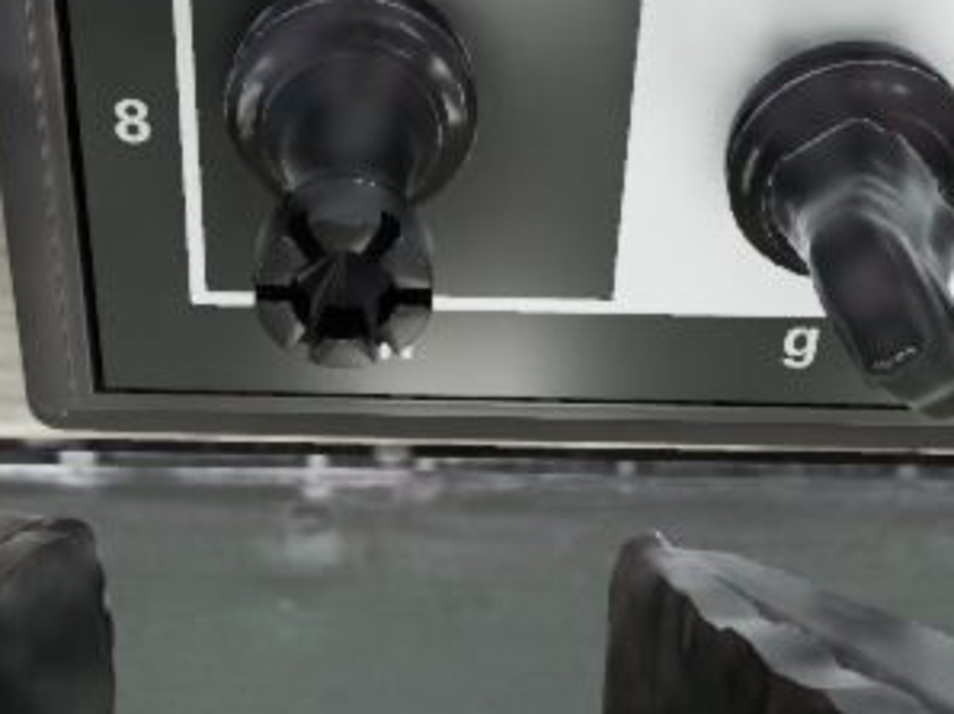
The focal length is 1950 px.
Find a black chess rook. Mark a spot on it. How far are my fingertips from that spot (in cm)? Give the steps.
Where the fingertips would meet: at (357, 502), depth ≈ 9.6 cm
Black chess rook: at (398, 104), depth ≈ 13.1 cm
Ahead = object depth − fingertip depth = 13.1 − 9.6 = 3.5 cm
Right of the fingertips ≈ 0.2 cm
Down from the fingertips ≈ -2.5 cm
Total distance = √(ahead² + right² + down²) = √(3.5² + 0.2² + (-2.5)²) = 4.3 cm
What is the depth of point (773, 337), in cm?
15.3
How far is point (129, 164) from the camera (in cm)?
14.5
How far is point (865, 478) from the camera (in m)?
0.182
